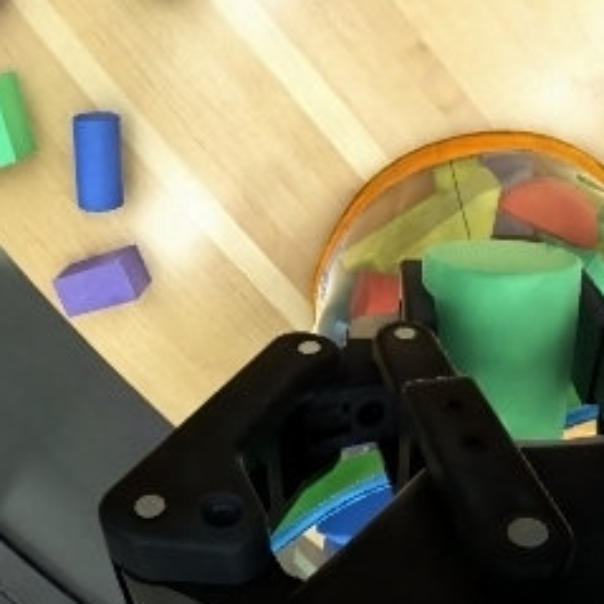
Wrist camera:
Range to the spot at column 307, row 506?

28.7 centimetres from the camera.

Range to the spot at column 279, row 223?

51.9 centimetres from the camera.

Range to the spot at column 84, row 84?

48.7 centimetres from the camera.

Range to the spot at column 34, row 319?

187.2 centimetres from the camera.

